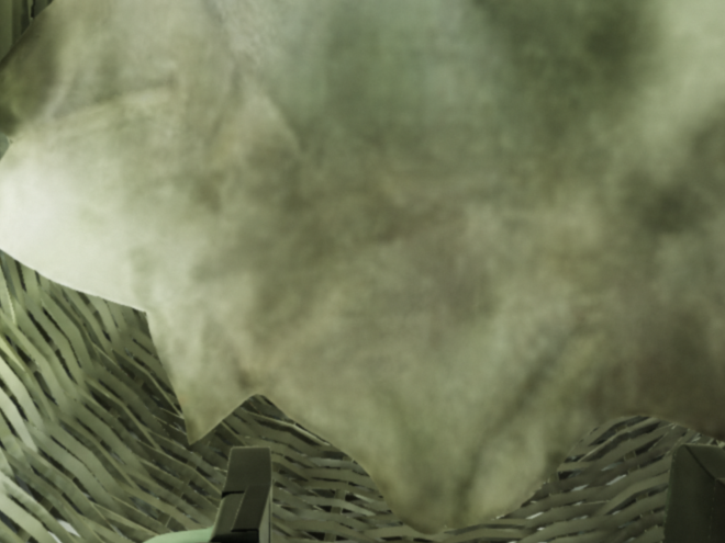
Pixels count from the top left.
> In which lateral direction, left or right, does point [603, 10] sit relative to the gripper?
right
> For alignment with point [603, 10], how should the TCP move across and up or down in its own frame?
1.2 inches to the right, 3.4 inches up
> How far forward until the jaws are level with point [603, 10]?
roughly 1.2 inches
